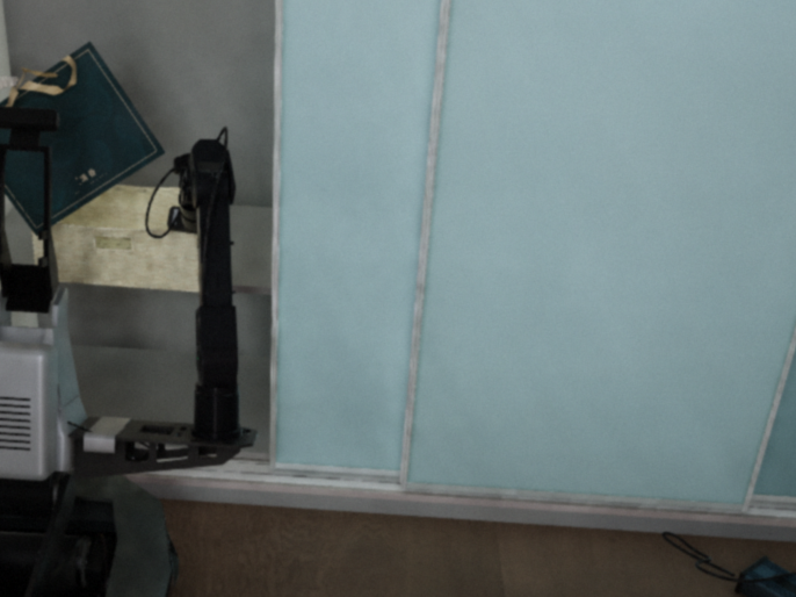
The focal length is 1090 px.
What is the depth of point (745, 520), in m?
2.52
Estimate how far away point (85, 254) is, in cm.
235.1
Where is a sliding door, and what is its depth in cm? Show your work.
Location: (348, 215)
Opposite edges: (272, 212), (422, 221)
Size in pixels = √((422 - 272)² + (221 - 212)²) = 150 px
Physical size ≈ 30.7 cm
Depth = focal length · physical size / size in pixels = 1090 · 30.7 / 150 = 223.1 cm
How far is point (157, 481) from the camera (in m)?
2.57
